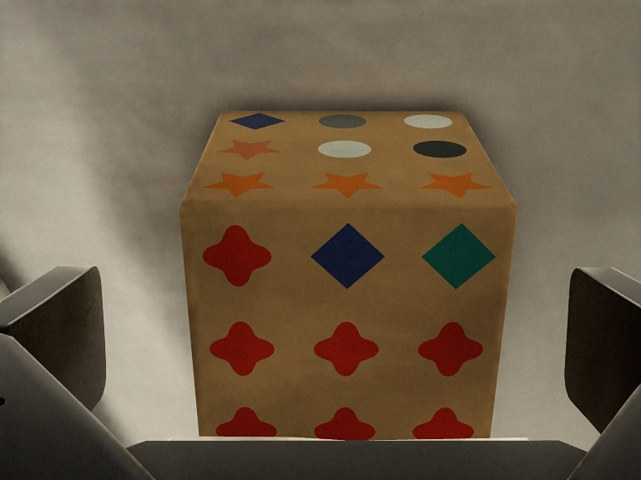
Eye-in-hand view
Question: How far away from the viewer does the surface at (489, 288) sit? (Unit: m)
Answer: 0.134

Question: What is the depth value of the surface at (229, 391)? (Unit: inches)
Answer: 5.7

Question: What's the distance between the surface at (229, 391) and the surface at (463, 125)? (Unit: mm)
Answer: 77

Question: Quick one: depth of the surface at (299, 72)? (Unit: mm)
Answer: 176

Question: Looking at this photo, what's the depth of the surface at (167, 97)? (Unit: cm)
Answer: 17.9

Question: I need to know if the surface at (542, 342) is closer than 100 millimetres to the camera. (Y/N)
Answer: N.

